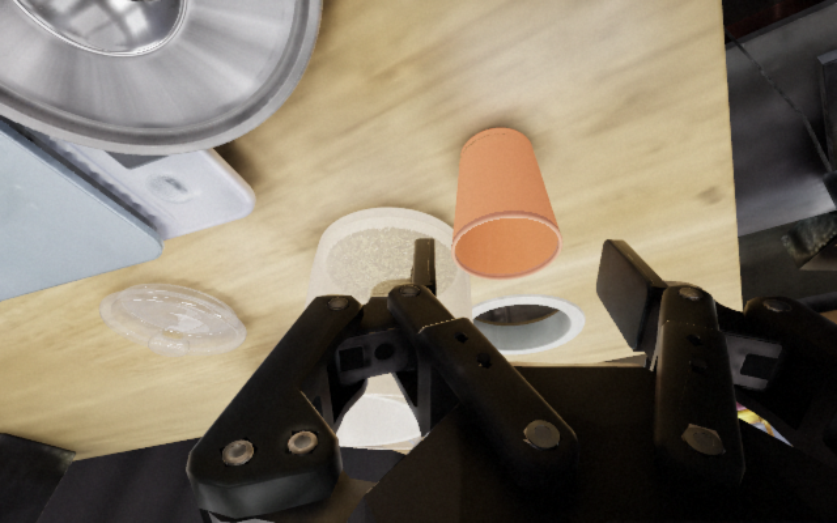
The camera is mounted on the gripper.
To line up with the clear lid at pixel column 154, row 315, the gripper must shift left.
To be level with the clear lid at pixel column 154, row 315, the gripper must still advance 3.6 inches.
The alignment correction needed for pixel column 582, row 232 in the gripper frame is 2.0 inches right and 0.8 inches down.
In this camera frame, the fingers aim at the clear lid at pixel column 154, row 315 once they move down.
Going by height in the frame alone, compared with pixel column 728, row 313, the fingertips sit higher.
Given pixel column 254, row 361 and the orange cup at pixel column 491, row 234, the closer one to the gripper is the orange cup at pixel column 491, row 234.
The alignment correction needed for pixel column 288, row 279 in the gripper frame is 4.7 inches left and 2.5 inches down.
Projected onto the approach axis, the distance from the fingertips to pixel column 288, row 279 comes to 3.7 inches.
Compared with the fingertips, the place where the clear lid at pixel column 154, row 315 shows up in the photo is lower.
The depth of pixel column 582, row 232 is 9.6 inches.
